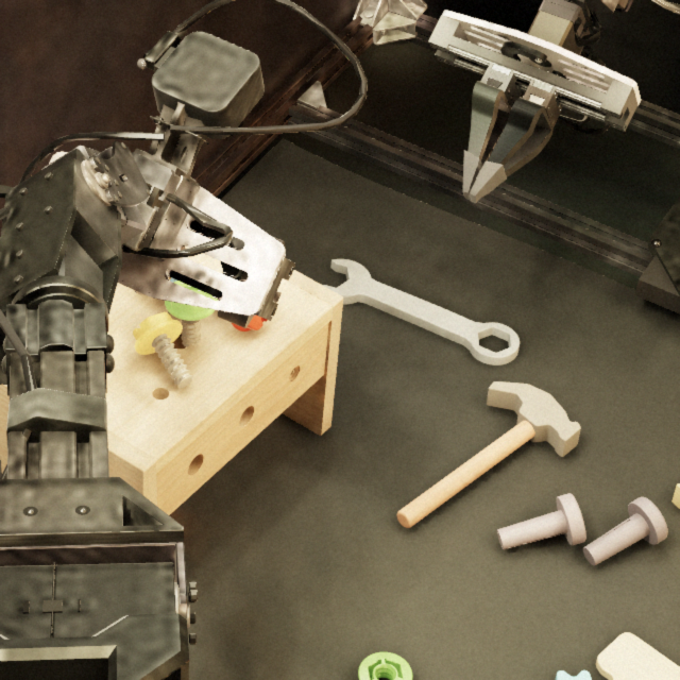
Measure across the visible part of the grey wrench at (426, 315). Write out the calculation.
Physical size ≈ 14.4 cm
Opposite edges: (346, 281), (517, 354)
Apparent size = √((517 − 346)² + (354 − 281)²) = 186 px
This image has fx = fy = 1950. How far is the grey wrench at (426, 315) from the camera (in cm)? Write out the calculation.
Distance = focal length × physical size ÷ apparent size = 1950 × 14.4 ÷ 186 = 151.0 cm
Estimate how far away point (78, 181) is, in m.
0.944
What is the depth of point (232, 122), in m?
1.053
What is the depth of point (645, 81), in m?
1.662
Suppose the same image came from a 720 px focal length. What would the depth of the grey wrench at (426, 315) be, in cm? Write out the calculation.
Distance = focal length × physical size ÷ apparent size = 720 × 14.4 ÷ 186 = 55.7 cm
